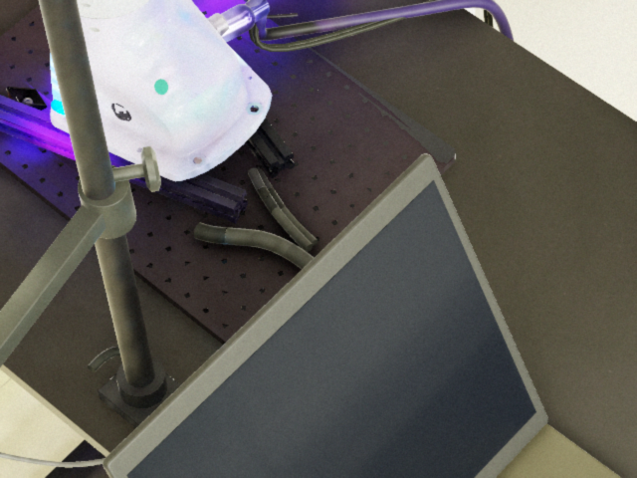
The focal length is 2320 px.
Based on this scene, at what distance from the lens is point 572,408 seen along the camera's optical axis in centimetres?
208.4

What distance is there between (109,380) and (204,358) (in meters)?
0.090

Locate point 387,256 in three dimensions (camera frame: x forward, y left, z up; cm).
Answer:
(186.4, -5.6, -1.4)

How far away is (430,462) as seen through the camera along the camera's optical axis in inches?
77.14

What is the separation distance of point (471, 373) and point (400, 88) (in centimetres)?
42.6

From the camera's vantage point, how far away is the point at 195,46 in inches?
85.05

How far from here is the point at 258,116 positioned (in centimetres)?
220.8

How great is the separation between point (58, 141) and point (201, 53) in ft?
0.587

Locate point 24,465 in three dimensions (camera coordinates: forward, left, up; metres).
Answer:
(3.030, 0.384, -0.296)

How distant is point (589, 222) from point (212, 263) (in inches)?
14.13

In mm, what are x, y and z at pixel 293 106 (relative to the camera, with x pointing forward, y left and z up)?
(2279, 25, 131)

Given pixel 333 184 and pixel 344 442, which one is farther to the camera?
pixel 333 184

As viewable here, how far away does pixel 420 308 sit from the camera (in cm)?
190.4

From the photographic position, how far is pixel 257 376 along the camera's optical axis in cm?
180.2

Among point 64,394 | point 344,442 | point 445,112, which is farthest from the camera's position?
point 445,112

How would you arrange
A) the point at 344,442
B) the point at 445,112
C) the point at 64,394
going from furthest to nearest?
the point at 445,112 > the point at 64,394 > the point at 344,442

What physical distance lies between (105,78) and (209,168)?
5.14 inches

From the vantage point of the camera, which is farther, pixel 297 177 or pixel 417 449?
pixel 297 177

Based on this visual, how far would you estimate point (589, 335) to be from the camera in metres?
2.126

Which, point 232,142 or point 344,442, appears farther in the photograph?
point 232,142

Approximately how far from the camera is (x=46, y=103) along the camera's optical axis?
229.4 centimetres

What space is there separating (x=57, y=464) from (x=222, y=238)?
0.267 metres

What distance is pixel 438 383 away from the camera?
6.369 feet
